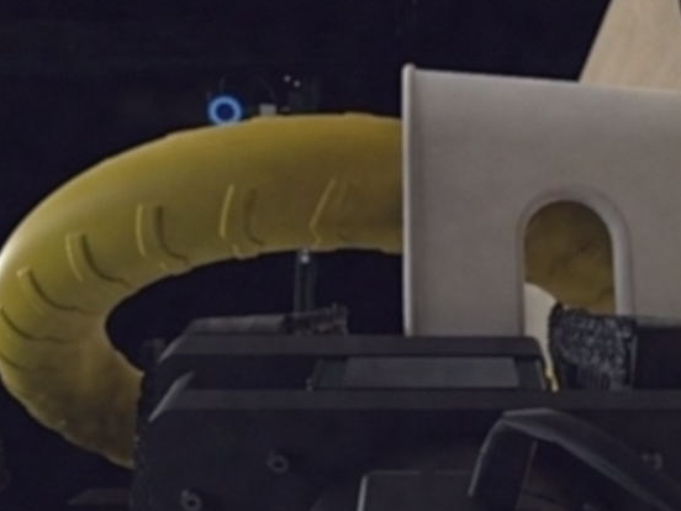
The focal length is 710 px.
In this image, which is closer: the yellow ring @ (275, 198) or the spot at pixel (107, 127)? The yellow ring @ (275, 198).
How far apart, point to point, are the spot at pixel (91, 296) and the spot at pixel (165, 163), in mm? Roughly 57mm.
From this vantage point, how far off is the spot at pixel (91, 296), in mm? Roughly 242mm.
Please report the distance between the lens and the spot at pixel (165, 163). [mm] Roughly 214mm.
